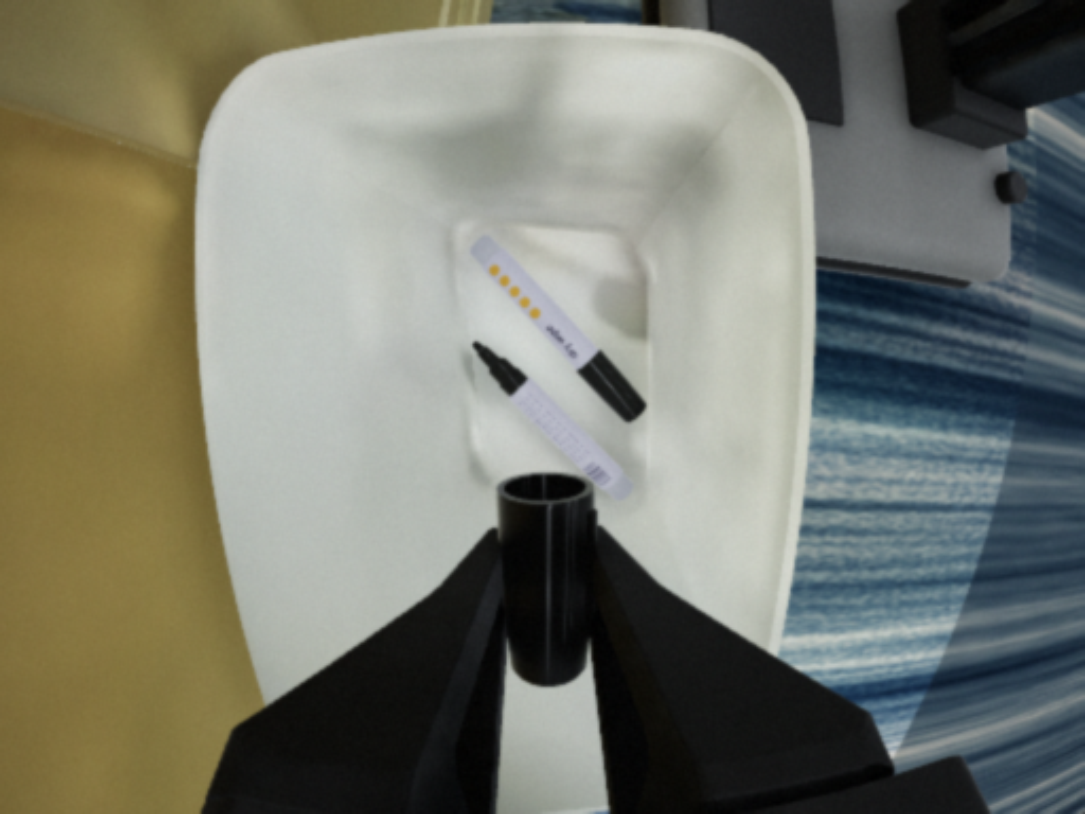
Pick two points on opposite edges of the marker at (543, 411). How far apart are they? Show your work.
Actual size ≈ 12.1 cm
Endpoints: (473, 341), (628, 495)
Apparent size = √((628 - 473)² + (495 - 341)²) = 218 px
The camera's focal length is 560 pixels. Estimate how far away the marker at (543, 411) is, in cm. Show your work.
Depth = focal length · actual size / apparent size = 560 · 12.1 / 218 = 31.1 cm
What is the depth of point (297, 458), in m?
0.16
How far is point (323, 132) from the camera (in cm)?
14.8
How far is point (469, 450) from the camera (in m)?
0.30
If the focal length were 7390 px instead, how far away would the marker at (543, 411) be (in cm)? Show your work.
Depth = focal length · actual size / apparent size = 7390 · 12.1 / 218 = 410.2 cm
